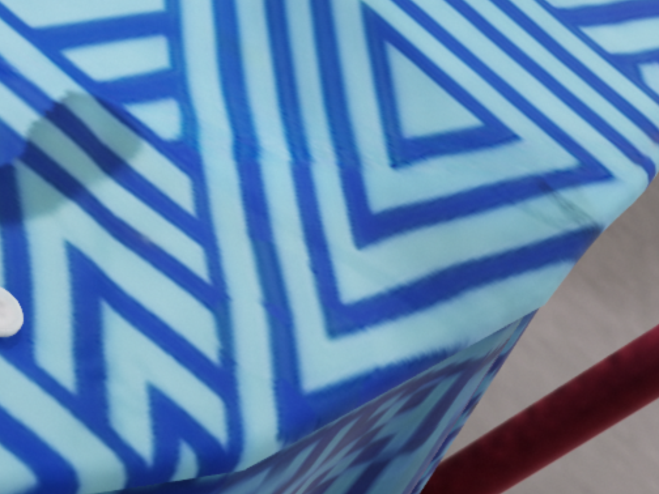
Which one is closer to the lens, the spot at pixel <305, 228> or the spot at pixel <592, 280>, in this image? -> The spot at pixel <305, 228>
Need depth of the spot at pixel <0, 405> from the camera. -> Approximately 41.8 cm
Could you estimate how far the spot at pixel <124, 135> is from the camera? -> Approximately 49.4 cm
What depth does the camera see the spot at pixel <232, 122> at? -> Approximately 52.0 cm
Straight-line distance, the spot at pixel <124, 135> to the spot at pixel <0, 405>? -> Approximately 9.3 cm
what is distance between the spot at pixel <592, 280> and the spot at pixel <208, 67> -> Approximately 161.8 cm
